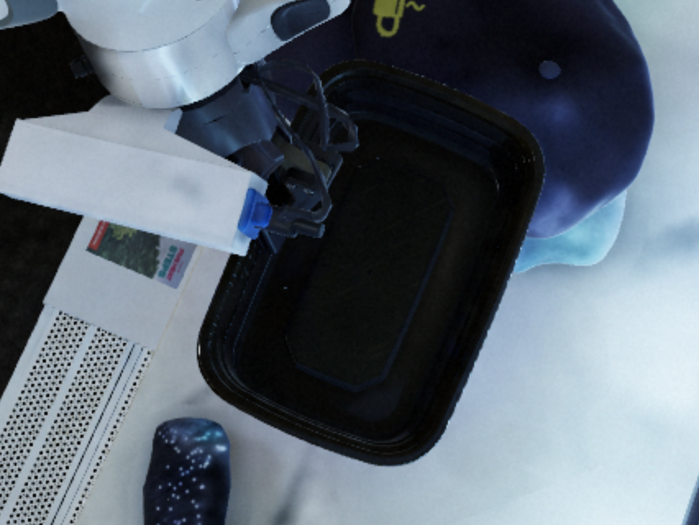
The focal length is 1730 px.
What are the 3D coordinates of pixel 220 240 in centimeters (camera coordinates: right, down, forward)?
(-6.0, -1.0, 80.6)

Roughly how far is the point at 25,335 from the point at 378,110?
38.03 inches

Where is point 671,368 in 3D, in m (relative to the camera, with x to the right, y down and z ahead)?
(0.216, 0.071, 1.169)

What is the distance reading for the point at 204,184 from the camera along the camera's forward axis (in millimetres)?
813

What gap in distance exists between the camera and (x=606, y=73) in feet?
3.621

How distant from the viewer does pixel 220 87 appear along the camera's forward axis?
840 mm

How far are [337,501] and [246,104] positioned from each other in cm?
35.3

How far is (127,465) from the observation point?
112.9 cm

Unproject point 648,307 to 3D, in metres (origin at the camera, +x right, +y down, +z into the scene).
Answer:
(0.203, 0.030, 1.177)

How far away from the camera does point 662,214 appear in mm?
1192

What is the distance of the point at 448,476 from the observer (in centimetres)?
114.2

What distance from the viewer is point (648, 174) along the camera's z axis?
119.8 centimetres

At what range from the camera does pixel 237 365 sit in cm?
101.7

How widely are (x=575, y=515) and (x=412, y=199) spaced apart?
9.84 inches

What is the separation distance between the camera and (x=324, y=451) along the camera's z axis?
1.140m
